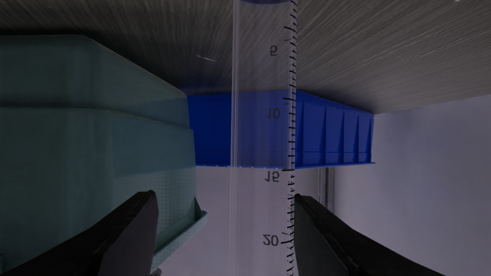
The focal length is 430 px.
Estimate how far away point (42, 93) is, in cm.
23.4
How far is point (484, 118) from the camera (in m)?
0.547
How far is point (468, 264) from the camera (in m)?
0.571
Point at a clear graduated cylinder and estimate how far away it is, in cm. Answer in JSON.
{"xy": [268, 21], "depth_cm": 12.5}
